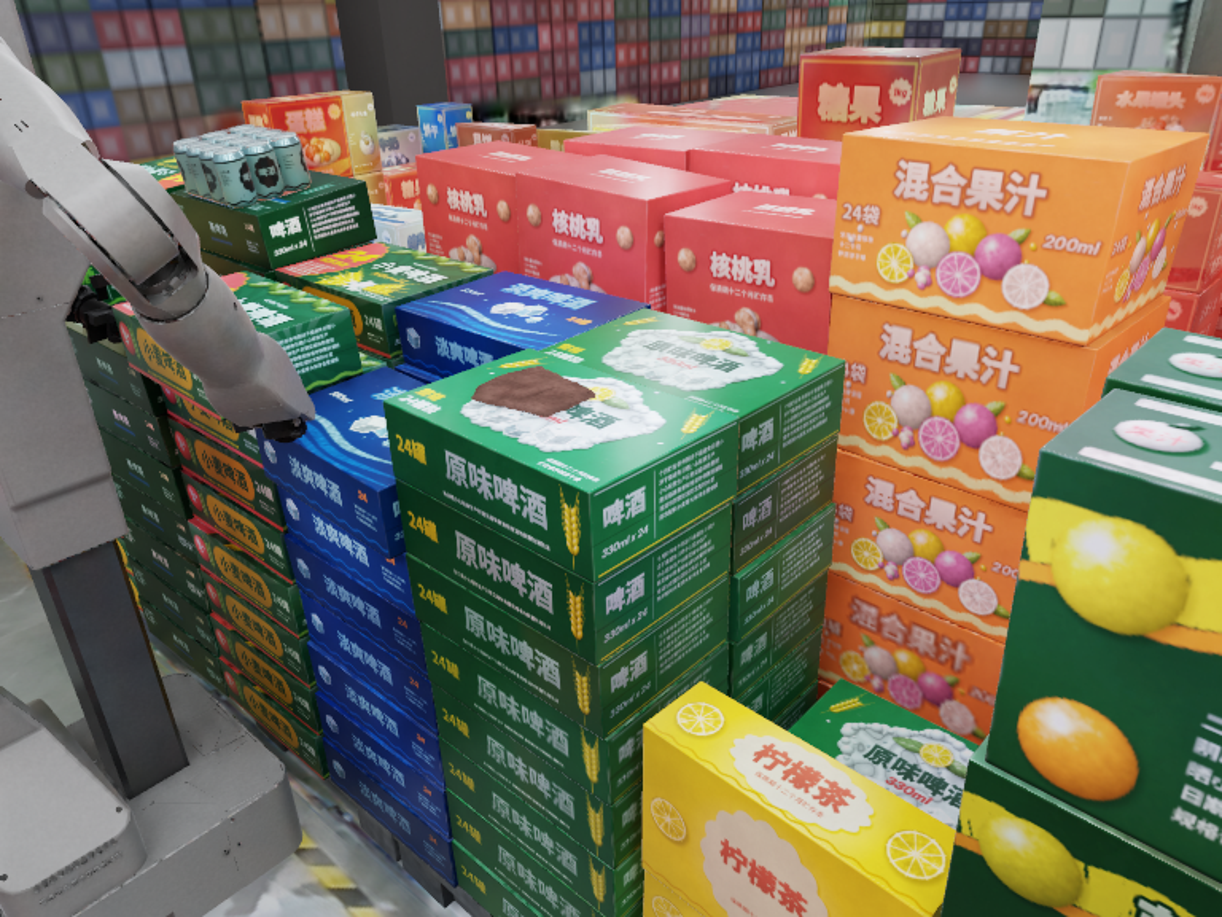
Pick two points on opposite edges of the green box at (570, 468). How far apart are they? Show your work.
Actual span: about 46.6 cm
Opposite edges: (383, 406), (710, 514)
Apparent span = sqrt((710 - 383)^2 + (514 - 406)^2) = 344 px
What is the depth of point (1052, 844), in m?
0.75
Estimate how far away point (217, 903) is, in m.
1.75
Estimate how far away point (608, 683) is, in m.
1.14
